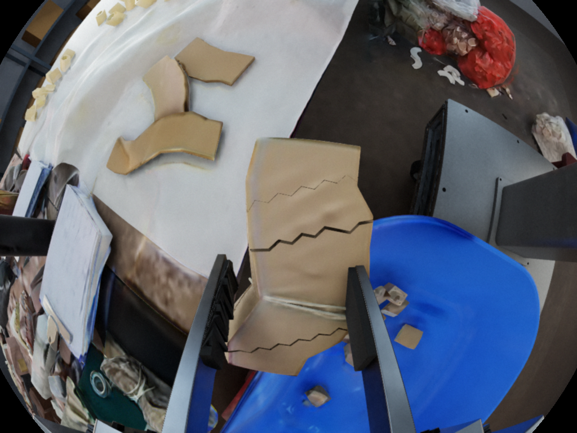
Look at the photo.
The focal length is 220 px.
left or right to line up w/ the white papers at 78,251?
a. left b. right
a. left

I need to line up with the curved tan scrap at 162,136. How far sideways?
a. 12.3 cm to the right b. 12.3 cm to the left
b. 12.3 cm to the left

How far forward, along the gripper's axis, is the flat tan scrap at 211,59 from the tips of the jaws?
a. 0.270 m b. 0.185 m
b. 0.185 m

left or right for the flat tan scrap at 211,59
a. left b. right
a. left

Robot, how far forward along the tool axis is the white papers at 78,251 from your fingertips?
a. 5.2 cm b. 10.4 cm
a. 5.2 cm

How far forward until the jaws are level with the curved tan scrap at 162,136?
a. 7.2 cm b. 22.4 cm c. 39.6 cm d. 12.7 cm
d. 12.7 cm

